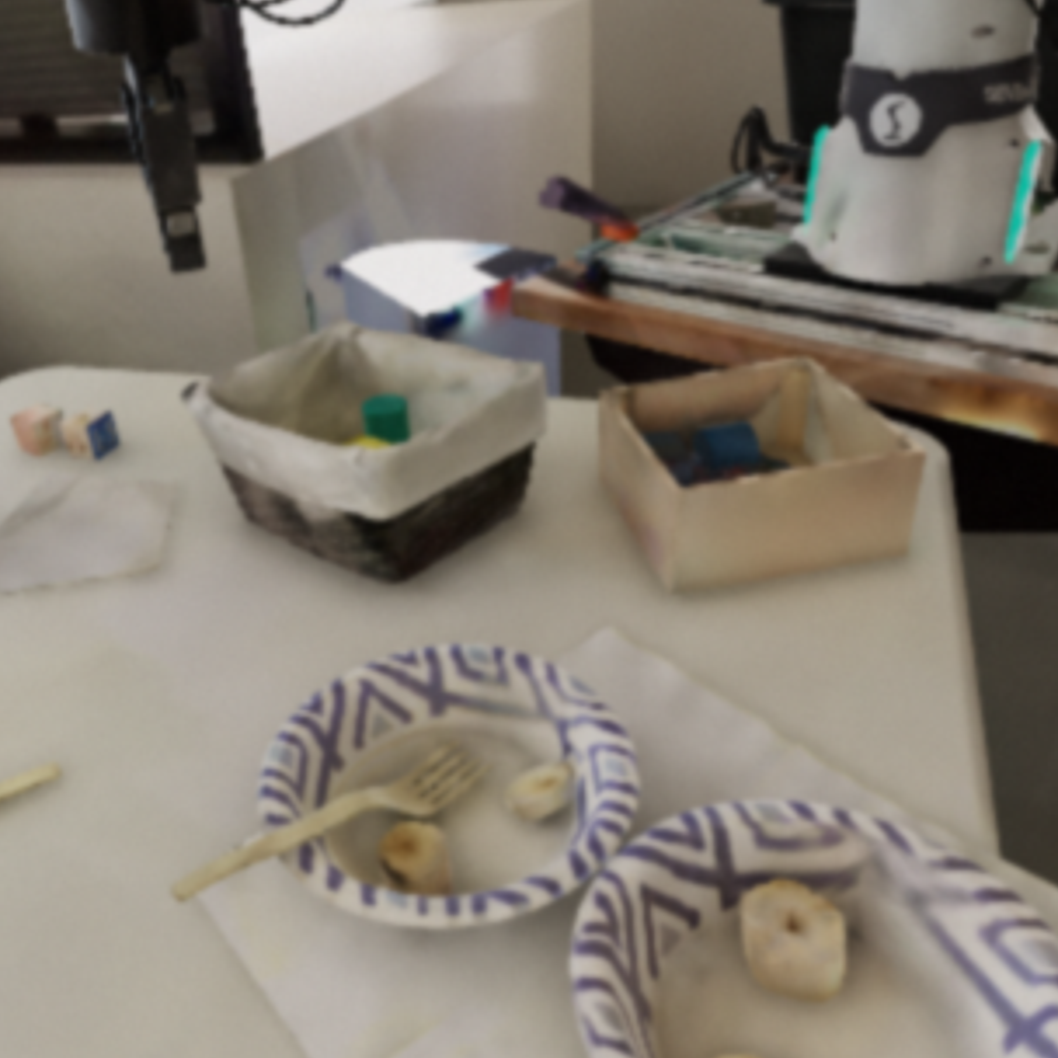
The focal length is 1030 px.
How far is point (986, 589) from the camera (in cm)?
165.1
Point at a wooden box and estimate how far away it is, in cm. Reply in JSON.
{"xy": [805, 506], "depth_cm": 53.1}
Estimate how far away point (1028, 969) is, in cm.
31.4
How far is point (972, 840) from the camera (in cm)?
39.7
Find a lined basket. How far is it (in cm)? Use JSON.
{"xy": [335, 506], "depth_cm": 56.1}
